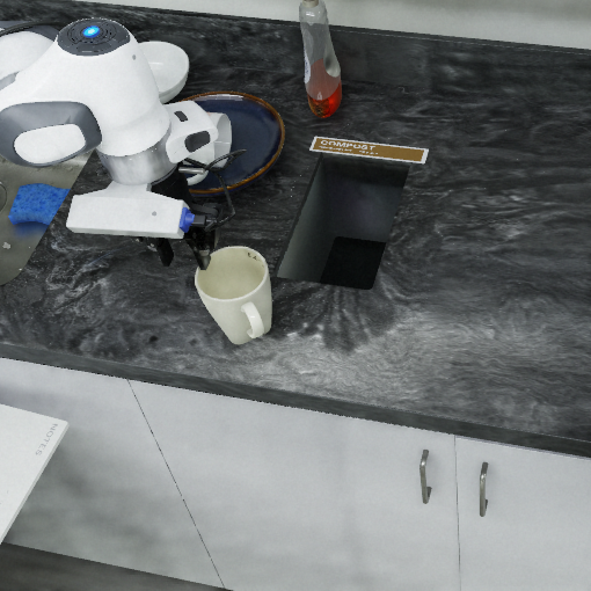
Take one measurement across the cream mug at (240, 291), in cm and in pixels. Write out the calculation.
Physical span ≈ 8.8 cm
Opposite edges: (207, 308), (269, 277)
Apparent span = √((269 − 207)² + (308 − 277)²) = 69 px
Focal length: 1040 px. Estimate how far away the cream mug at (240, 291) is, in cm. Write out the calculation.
Distance = focal length × physical span / apparent span = 1040 × 8.8 / 69 = 132.6 cm
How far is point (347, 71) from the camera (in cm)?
170.9
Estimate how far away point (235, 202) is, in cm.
155.7
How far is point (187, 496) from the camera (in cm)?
167.4
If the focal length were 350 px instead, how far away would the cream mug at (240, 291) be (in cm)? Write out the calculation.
Distance = focal length × physical span / apparent span = 350 × 8.8 / 69 = 44.6 cm
